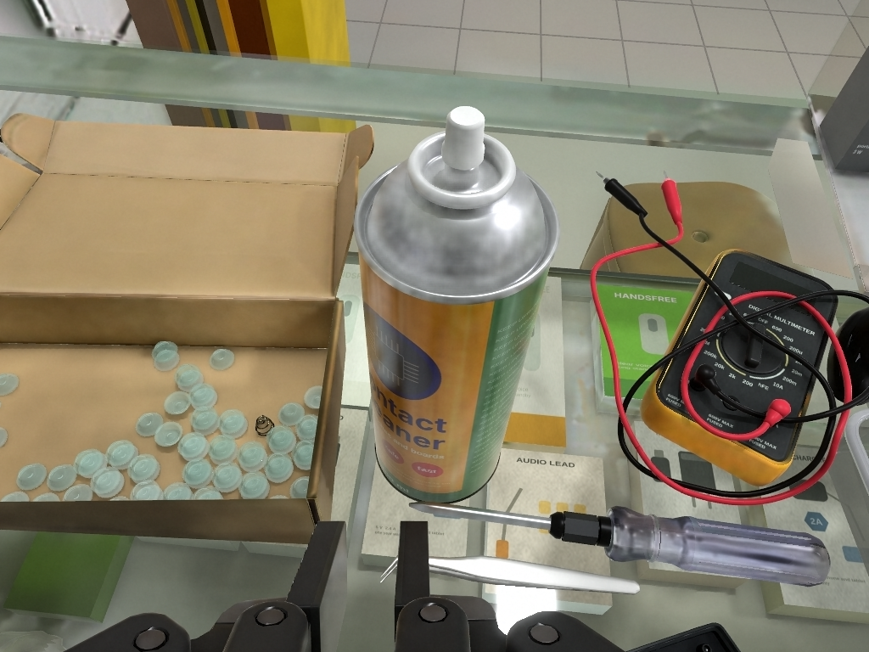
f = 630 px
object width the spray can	6 cm.
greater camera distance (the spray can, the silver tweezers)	The silver tweezers.
